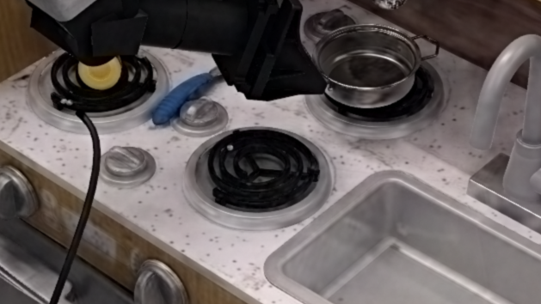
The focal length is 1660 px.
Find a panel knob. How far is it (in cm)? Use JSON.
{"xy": [156, 282], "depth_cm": 144.9}
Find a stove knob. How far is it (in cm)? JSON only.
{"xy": [128, 167], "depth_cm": 148.1}
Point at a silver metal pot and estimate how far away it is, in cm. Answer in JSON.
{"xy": [394, 59], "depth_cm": 156.5}
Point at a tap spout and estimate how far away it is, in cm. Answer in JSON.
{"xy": [533, 109], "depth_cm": 141.2}
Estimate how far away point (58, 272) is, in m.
1.57
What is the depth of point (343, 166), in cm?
151.4
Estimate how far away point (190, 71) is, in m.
1.61
